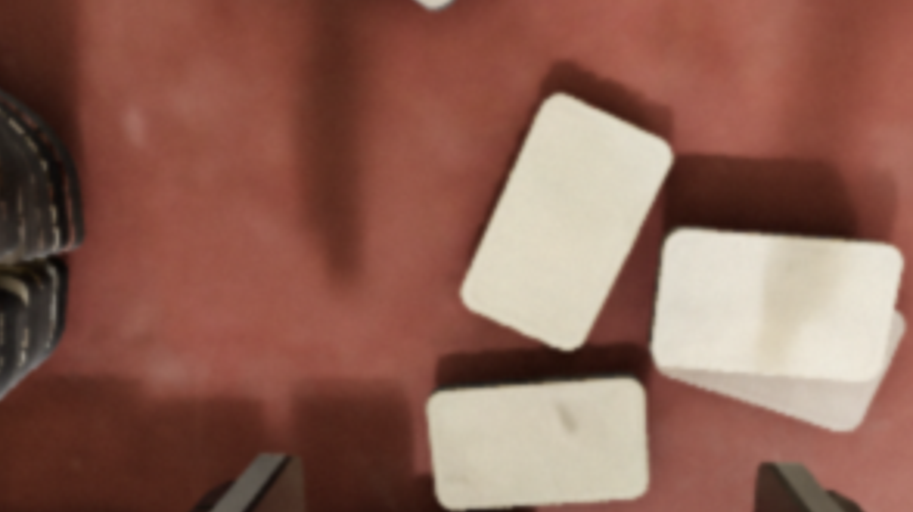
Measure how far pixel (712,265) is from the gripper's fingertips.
5.8cm
